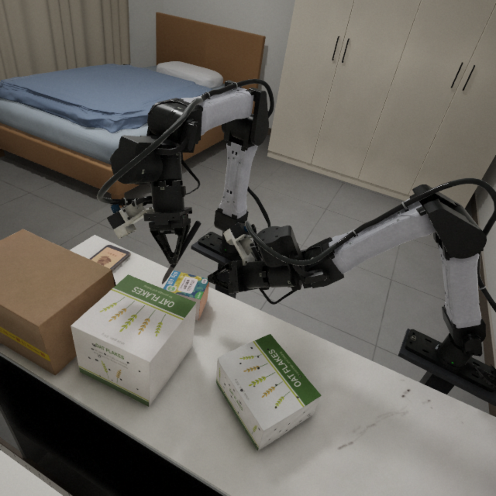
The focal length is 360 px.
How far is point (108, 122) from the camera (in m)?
2.303
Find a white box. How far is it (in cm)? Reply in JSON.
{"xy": [258, 373], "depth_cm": 69.5}
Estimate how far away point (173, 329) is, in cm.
67.0
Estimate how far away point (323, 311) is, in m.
1.954
